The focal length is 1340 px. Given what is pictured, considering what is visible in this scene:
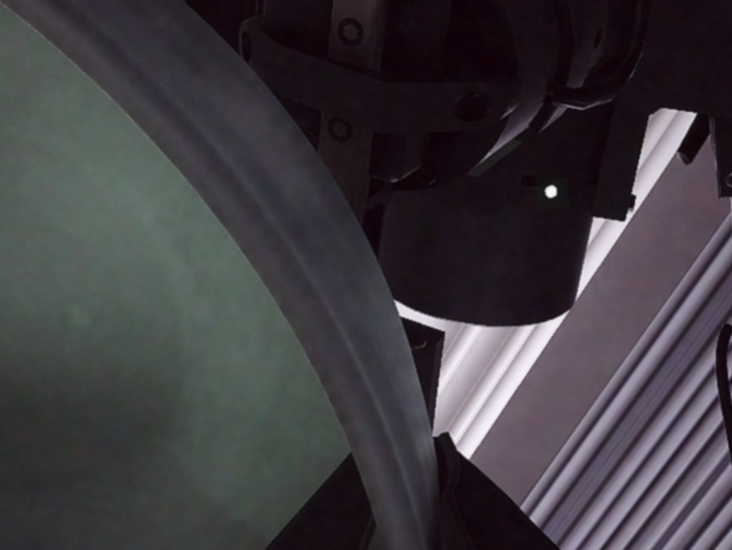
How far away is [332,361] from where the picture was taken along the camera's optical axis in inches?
3.71

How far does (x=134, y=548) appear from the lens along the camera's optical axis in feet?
0.566

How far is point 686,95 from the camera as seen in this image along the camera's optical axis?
1.062ft

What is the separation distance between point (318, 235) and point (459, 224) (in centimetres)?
25.2

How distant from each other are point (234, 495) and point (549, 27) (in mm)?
149

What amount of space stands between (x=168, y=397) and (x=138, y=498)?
0.62 inches

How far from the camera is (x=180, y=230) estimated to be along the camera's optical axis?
0.503 feet

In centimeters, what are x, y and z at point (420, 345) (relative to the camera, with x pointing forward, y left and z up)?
(25.6, -1.0, -1.3)

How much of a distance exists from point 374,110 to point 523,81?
0.036 meters

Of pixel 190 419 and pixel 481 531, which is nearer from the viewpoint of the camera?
pixel 481 531

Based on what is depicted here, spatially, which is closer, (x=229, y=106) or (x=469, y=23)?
(x=229, y=106)

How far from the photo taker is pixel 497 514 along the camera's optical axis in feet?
0.356

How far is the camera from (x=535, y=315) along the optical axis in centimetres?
36.3

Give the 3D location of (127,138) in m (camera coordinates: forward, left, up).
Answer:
(0.149, 0.026, 0.015)

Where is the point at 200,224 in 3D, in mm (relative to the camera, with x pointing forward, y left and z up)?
(151, 18, 6)

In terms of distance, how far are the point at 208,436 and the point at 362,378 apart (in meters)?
0.072

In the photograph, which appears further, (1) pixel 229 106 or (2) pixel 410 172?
(2) pixel 410 172

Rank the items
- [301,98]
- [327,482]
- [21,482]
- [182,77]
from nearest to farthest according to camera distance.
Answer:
[182,77]
[327,482]
[21,482]
[301,98]

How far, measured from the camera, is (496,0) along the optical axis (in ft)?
0.857

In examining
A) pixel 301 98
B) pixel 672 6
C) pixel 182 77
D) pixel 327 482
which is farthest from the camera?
pixel 672 6

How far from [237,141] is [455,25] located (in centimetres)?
17.9

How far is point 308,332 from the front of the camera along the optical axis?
0.094 m

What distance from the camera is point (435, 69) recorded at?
0.257m
